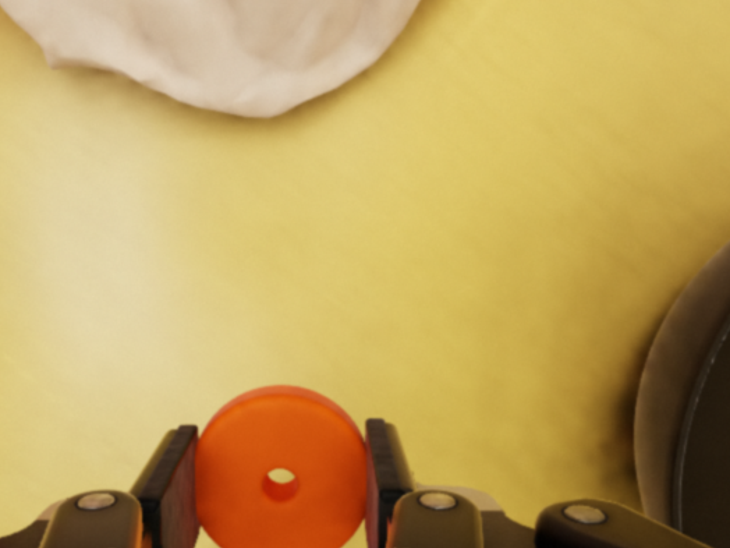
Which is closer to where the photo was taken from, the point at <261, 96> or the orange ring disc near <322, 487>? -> The orange ring disc near <322, 487>.
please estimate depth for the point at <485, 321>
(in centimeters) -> Roughly 23.0 cm.
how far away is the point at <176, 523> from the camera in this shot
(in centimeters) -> Roughly 11.0 cm.
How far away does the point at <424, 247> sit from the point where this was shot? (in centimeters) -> Roughly 22.6 cm.
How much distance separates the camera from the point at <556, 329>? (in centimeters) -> Roughly 23.3 cm.
